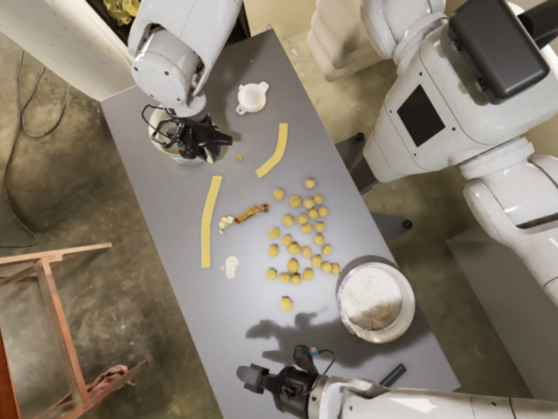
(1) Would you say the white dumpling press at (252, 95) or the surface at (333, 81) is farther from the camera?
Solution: The surface at (333, 81).
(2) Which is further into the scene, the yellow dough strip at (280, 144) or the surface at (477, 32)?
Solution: The yellow dough strip at (280, 144).
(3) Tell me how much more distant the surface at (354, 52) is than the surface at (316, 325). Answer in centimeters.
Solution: About 83.5 centimetres.
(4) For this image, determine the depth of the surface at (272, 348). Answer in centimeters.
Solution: About 62.9 centimetres.
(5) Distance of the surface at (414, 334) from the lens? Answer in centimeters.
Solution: About 60.8 centimetres.
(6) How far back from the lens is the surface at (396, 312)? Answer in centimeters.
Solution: About 58.2 centimetres.
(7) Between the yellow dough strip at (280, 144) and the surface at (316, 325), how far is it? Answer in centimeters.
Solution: About 57.1 centimetres.
